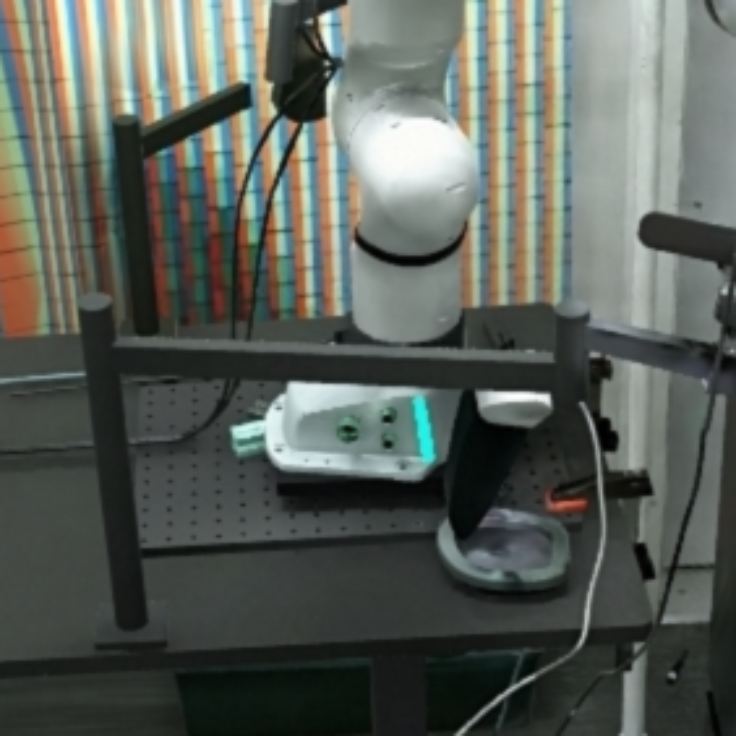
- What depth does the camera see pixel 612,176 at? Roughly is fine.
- Approximately 298 centimetres.
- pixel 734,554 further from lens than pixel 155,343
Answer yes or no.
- Yes
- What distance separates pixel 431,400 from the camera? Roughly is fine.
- It's about 200 centimetres away.
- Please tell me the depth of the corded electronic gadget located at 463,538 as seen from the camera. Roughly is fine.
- Maybe 197 centimetres.
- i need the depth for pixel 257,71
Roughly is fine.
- About 276 centimetres.
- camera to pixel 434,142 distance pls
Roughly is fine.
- Estimated at 181 centimetres.
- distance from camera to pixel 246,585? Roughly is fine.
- 195 centimetres.
